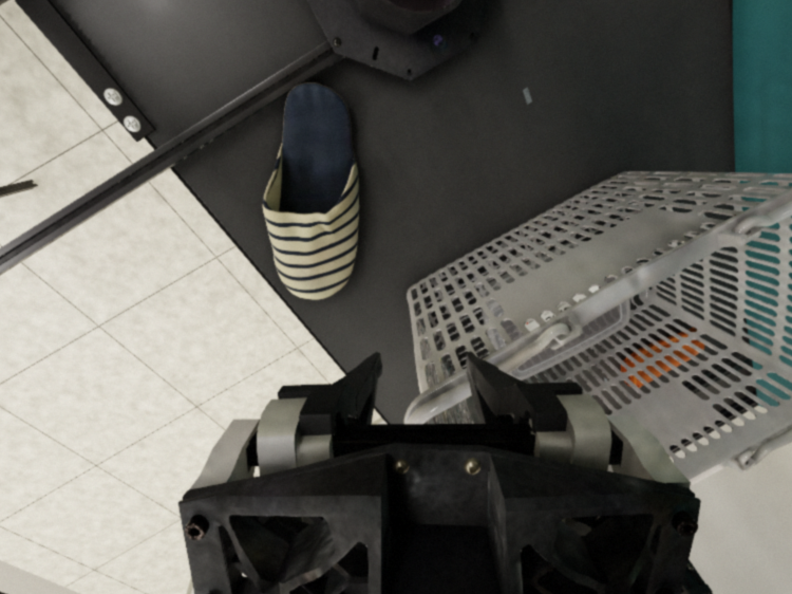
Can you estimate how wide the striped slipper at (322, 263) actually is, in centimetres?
10.5 centimetres
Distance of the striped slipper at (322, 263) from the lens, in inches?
16.8 inches
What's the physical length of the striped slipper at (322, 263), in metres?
0.250 metres
